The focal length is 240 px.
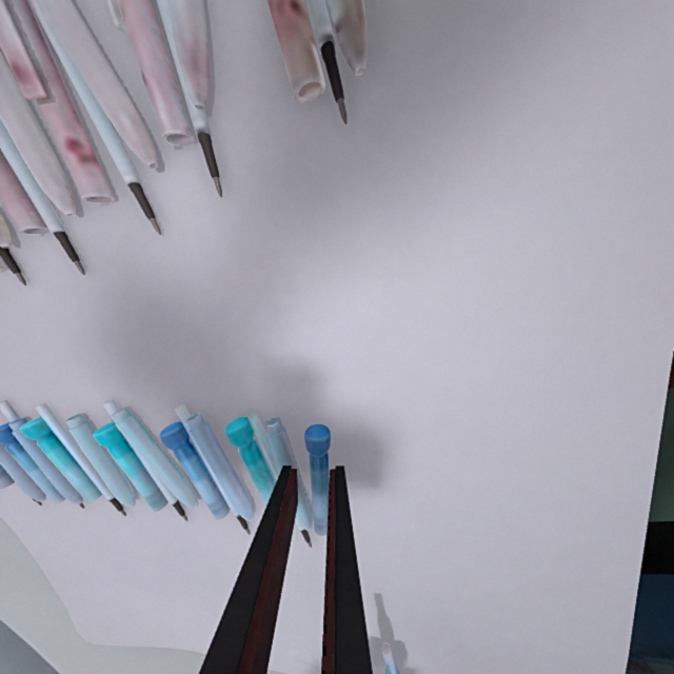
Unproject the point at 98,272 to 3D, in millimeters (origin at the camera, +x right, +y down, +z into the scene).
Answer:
(-123, -33, 126)

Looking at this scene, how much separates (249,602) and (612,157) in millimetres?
173

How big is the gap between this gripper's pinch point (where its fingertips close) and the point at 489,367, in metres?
0.10

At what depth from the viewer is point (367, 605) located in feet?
0.60

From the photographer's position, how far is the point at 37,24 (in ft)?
0.29

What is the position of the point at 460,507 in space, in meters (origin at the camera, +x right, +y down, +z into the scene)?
(0.068, 0.094, 0.134)

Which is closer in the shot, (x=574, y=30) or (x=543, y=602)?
(x=574, y=30)

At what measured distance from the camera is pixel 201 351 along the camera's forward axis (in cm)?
13.1

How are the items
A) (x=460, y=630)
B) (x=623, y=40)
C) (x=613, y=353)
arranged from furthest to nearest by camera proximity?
(x=460, y=630), (x=613, y=353), (x=623, y=40)

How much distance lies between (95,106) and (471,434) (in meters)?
0.21

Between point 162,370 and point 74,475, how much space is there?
0.13 metres

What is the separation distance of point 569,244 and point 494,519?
0.14 m

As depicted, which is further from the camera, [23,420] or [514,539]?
[23,420]

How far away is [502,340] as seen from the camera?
100mm

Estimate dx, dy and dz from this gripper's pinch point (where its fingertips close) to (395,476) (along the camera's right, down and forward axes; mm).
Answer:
(45, -1, 10)

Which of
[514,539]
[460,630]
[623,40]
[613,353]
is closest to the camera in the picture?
[623,40]

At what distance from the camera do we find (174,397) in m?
0.15

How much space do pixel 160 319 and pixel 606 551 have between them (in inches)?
10.30

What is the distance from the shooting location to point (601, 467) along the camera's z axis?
111 millimetres

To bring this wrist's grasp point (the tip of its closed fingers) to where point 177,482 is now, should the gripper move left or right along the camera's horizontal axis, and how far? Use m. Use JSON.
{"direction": "left", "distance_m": 0.095}

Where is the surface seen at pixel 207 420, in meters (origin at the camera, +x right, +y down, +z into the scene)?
(-0.079, 0.051, 0.148)

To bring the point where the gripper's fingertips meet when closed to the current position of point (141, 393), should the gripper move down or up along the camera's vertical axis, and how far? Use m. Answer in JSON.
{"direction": "up", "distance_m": 0.044}

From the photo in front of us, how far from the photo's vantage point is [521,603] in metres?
0.15

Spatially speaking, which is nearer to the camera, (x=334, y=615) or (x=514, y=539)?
(x=334, y=615)

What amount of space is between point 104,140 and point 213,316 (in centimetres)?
7.9

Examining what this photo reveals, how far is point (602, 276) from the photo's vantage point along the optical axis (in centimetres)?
8.6

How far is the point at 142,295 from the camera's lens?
126 mm
